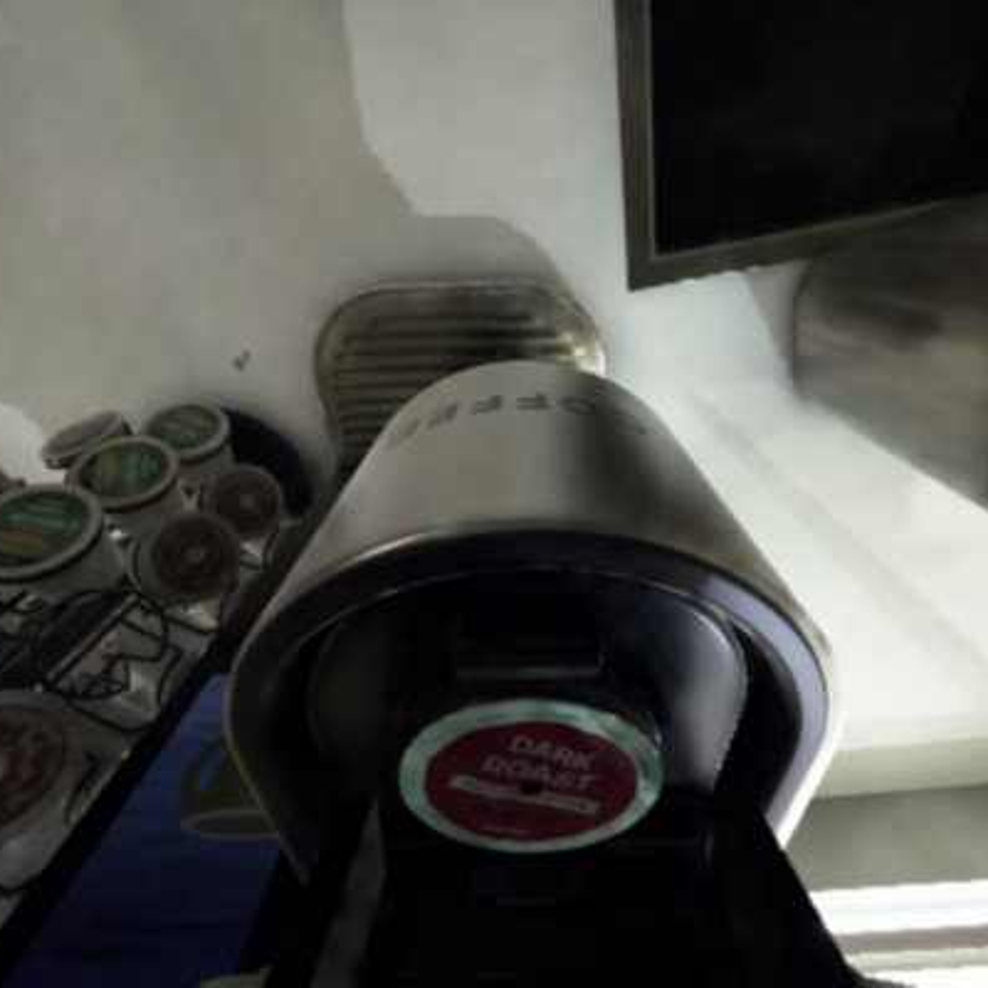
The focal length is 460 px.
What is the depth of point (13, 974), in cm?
11.2
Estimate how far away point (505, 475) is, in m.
0.08
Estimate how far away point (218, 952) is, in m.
0.12
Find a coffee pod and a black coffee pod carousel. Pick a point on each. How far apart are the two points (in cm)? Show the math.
Coffee pod: at (566, 757), depth: about 8.4 cm
Black coffee pod carousel: at (75, 626), depth: about 24.9 cm
Gap across the image: about 24.7 cm
Depth gap = 24.9 - 8.4 = 16.5 cm
Total distance = sqrt(gap across the image^2 + depth gap^2) = sqrt(24.7^2 + 16.5^2) = 29.7 cm
